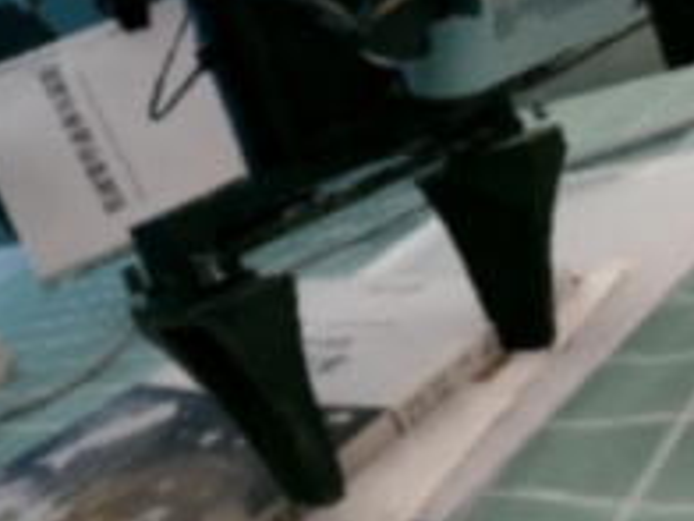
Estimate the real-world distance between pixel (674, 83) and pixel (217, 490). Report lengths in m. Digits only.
0.462
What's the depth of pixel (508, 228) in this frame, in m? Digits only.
0.340
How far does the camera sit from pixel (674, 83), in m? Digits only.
0.659
